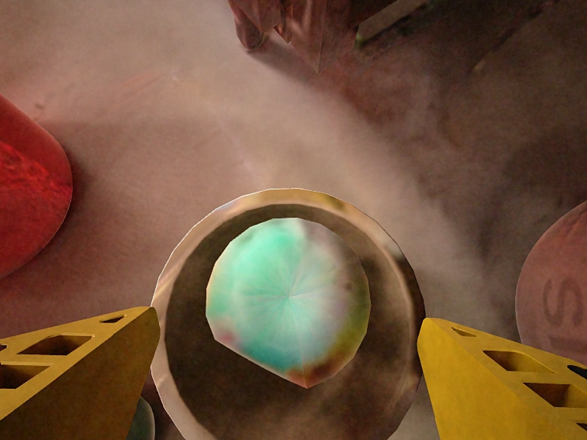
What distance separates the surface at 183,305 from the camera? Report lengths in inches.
Roughly 5.5 in from the viewpoint.
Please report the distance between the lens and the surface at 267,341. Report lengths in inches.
It's 3.2 in away.
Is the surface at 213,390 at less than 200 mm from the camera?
yep
